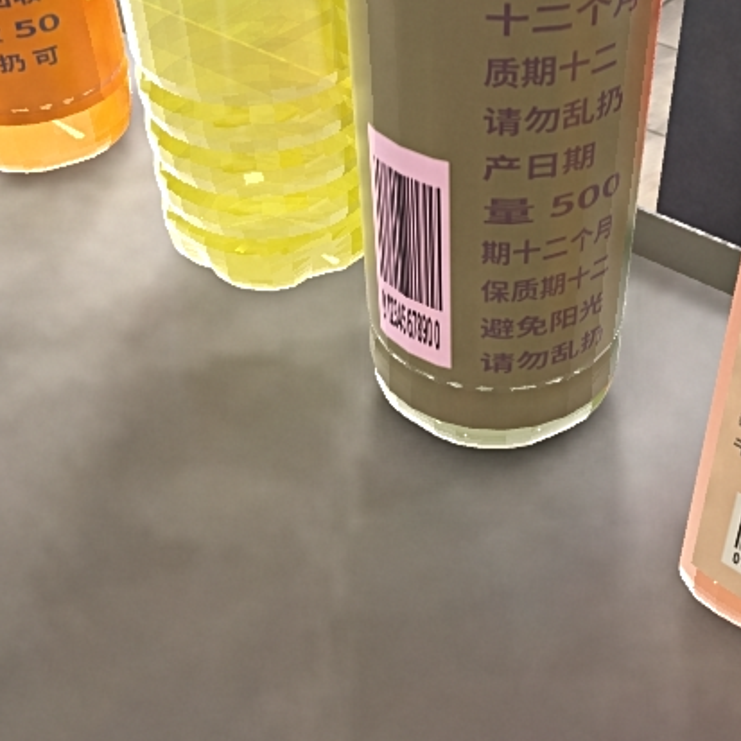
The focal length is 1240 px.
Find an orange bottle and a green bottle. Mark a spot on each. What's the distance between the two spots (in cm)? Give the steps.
Orange bottle: at (24, 22), depth ≈ 35.7 cm
Green bottle: at (535, 182), depth ≈ 25.2 cm
Offset in the image plane ≈ 15.9 cm
Depth offset = 35.7 − 25.2 = 10.5 cm
Distance = √(offset in the image plane² + depth offset²) = √(15.9² + 10.5²) = 19.1 cm
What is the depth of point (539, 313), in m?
0.278
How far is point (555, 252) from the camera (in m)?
0.267
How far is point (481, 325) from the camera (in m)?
0.279
